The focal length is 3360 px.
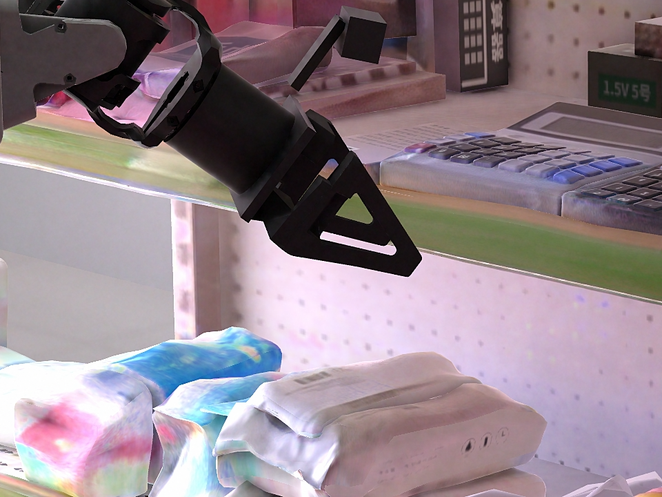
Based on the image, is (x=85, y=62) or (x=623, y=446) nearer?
(x=85, y=62)

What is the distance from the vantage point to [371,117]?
2.410 metres

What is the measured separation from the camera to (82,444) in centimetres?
244.5

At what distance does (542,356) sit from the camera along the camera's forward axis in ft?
8.380

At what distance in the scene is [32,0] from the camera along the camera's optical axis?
1.966 metres

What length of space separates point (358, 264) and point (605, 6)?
22.78 inches

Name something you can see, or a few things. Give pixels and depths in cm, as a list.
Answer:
- white packet (506, 435): 233.0 cm
- tissue pack (85, 411): 245.7 cm

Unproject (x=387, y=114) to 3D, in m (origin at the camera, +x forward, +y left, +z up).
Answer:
(2.418, -0.041, 0.096)

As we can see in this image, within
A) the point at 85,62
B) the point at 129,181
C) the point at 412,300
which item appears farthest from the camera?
the point at 412,300

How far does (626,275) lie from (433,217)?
164mm

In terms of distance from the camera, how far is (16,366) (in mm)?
2693

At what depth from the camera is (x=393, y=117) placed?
2.407 m

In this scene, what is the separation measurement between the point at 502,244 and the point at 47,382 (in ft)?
2.193

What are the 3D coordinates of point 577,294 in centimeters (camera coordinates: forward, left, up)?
(251.6, -18.4, -3.4)

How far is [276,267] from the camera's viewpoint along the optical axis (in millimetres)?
2760

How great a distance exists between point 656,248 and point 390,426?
0.332 metres

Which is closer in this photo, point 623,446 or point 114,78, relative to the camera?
point 114,78

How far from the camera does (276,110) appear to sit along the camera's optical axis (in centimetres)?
194.8
